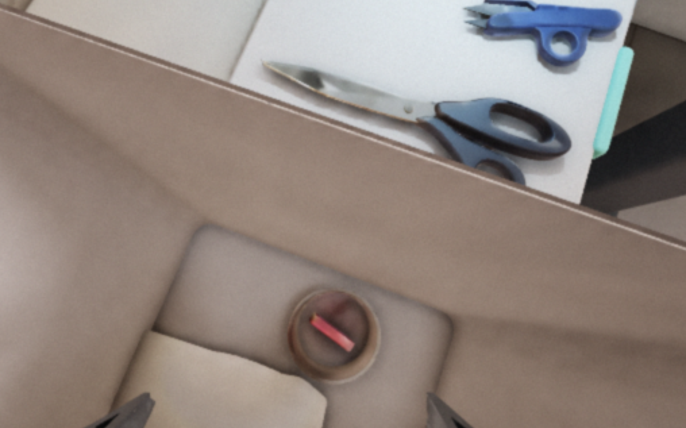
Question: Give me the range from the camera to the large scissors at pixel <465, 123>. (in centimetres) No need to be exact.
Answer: 28 cm

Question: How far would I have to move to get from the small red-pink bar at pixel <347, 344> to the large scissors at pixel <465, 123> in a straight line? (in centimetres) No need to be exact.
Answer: 18 cm

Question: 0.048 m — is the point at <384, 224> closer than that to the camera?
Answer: no

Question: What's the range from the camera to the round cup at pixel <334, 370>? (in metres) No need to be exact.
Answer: 0.25 m

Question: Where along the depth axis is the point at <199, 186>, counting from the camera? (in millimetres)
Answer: 165 mm

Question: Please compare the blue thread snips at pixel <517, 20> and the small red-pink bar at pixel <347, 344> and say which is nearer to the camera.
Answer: the small red-pink bar

